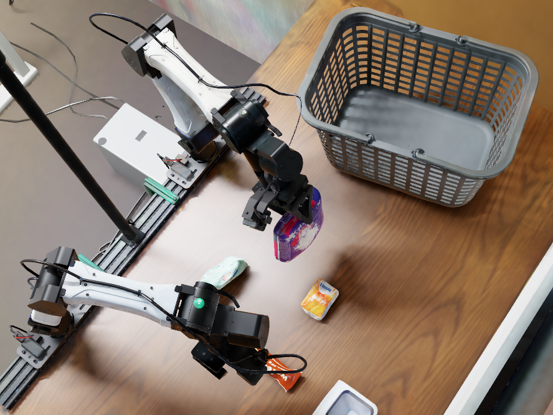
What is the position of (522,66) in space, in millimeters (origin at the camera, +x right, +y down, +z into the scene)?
(493, -283, 1424)

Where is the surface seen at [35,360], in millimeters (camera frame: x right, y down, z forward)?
(-509, 323, 1536)

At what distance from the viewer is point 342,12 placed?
4.929 ft

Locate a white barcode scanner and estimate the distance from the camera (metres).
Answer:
[350,402], 1.416 metres

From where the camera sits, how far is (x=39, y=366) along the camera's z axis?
5.010ft

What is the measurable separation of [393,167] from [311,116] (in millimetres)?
212

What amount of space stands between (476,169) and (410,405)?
0.545m

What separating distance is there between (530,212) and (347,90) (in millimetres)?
521

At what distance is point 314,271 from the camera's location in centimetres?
158.1

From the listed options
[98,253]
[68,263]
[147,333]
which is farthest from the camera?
[98,253]

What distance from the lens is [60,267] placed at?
112.3cm

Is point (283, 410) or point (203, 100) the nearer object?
point (203, 100)

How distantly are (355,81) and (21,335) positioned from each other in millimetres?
933

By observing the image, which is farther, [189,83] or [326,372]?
[326,372]

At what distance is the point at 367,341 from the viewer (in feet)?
4.952

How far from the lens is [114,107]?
267.5cm

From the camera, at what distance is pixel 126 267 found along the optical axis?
1.624 meters

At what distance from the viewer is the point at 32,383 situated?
1543mm

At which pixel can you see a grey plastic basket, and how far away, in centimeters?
[402,154], 137.0 centimeters
